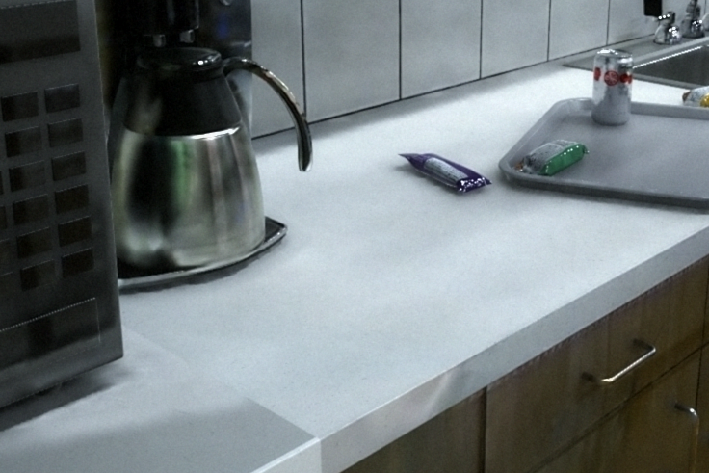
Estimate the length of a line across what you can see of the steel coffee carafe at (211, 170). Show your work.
Actual span ≈ 19.4 cm
Edge pixels: (208, 66), (215, 268)
Apparent span = sqrt((215 - 208)^2 + (268 - 66)^2) = 202 px
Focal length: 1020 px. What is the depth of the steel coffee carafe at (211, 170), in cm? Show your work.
Distance from the camera = focal length * actual span / apparent span = 1020 * 19.4 / 202 = 98.0 cm
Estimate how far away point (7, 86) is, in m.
0.681
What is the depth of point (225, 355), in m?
0.846
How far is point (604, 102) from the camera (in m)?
1.485
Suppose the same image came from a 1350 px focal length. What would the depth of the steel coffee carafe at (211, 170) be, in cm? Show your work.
Distance from the camera = focal length * actual span / apparent span = 1350 * 19.4 / 202 = 129.7 cm
